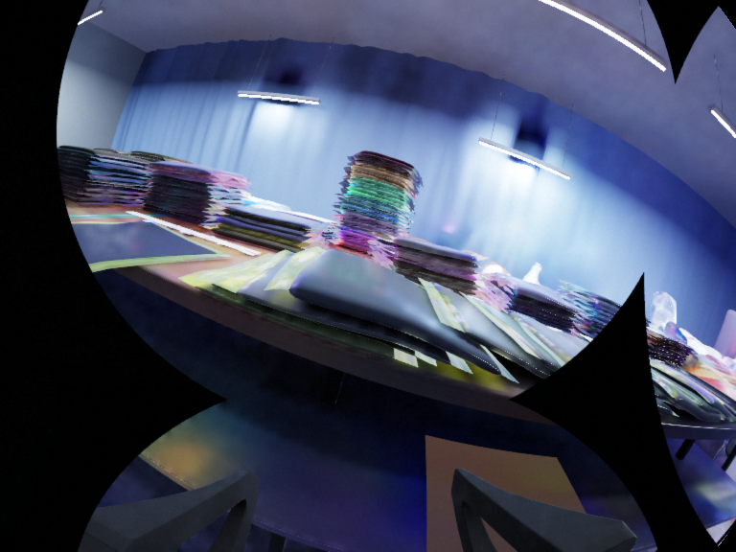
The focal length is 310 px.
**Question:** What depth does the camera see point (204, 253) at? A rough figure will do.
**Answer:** Depth: 50 centimeters.

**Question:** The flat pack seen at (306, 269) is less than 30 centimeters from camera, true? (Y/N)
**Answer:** N

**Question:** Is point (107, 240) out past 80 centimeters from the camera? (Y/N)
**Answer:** N

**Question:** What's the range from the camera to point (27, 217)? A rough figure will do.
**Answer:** I'd say 1 centimeter.

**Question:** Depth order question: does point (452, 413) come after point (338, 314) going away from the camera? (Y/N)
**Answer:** Y

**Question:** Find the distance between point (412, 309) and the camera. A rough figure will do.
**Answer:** About 35 centimeters from the camera.

